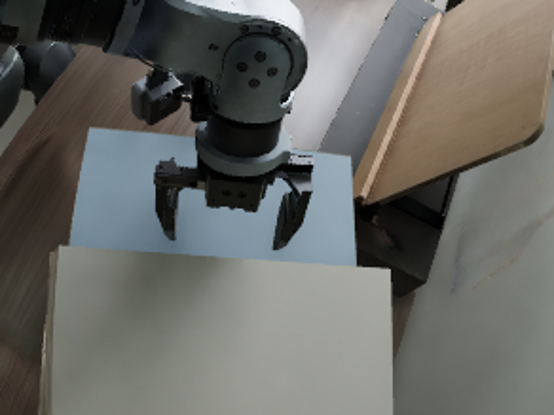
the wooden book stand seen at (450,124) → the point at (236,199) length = 0.279 metres
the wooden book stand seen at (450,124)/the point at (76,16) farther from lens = the wooden book stand seen at (450,124)
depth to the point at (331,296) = 0.377 metres
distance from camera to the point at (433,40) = 0.718 metres
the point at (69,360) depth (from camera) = 0.326 metres
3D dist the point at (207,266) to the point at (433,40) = 0.527 metres
